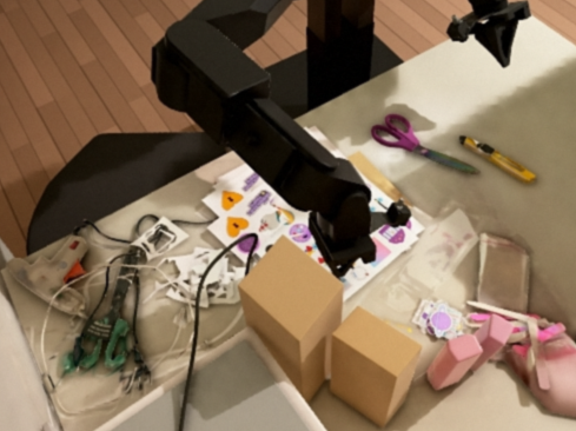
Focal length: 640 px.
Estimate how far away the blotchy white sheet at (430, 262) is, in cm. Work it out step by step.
Real span ≈ 7.2 cm
Edge pixels: (413, 248), (449, 277)
Span in pixels = √((449 - 413)² + (277 - 248)²) = 46 px
Distance from the camera = focal length × real span / span in pixels = 640 × 7.2 / 46 = 100.2 cm
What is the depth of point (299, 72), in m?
1.96
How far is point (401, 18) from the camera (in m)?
2.45
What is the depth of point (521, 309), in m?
0.95
